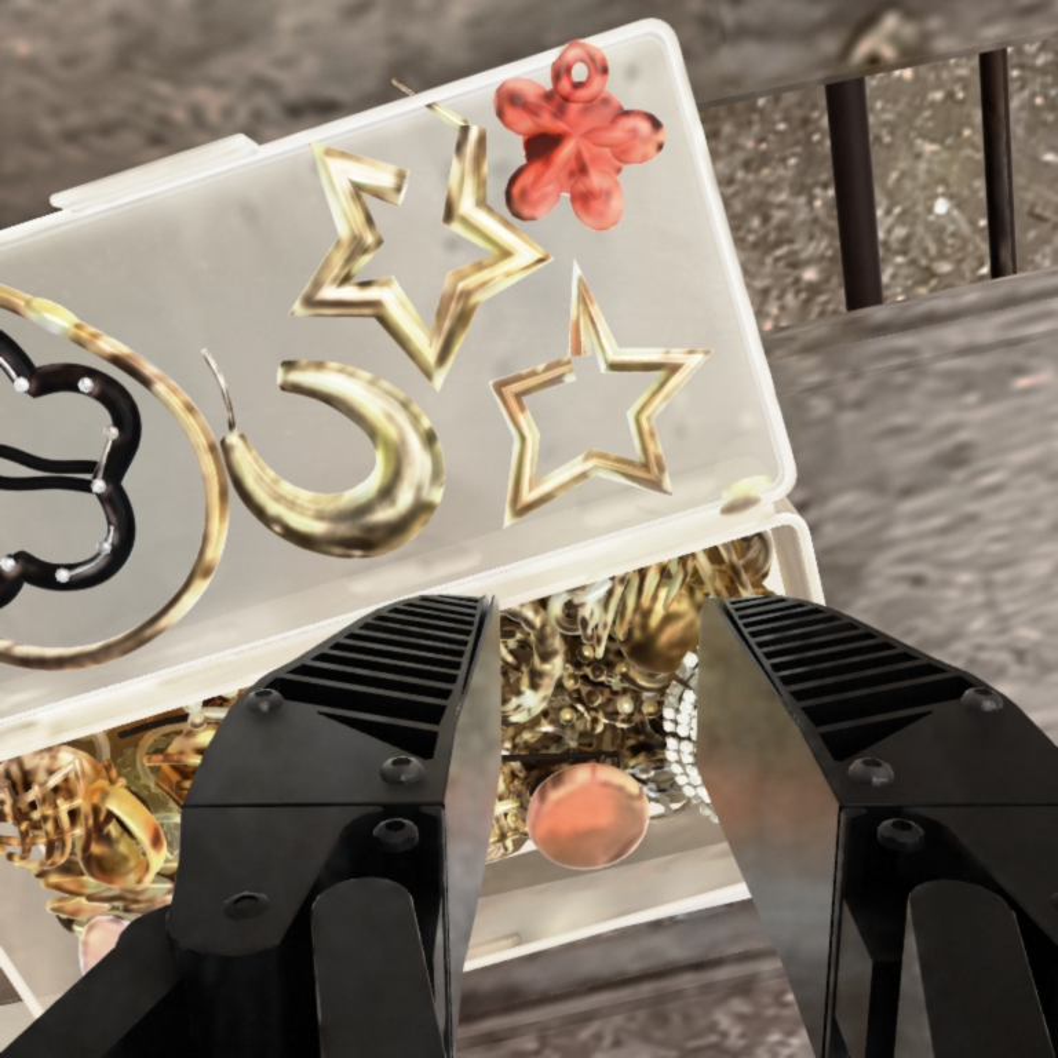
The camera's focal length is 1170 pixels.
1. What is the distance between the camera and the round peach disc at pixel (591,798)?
~0.21 m.
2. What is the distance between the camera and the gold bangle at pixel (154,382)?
~0.18 m.
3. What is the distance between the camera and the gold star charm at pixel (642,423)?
~0.18 m.
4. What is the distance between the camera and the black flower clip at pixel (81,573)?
~0.18 m.
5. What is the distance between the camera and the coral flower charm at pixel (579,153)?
~0.17 m.
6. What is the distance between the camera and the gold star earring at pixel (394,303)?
~0.17 m.
